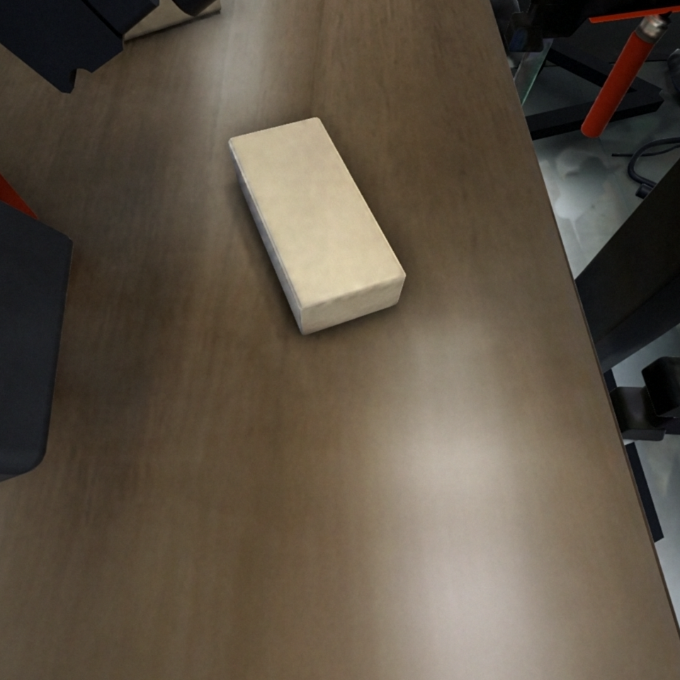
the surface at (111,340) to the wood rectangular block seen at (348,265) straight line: 0.064 metres
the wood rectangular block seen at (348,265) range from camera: 0.105 metres
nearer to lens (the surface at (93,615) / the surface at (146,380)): the surface at (93,615)
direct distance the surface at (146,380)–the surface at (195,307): 0.023 metres
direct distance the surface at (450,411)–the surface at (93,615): 0.088 metres
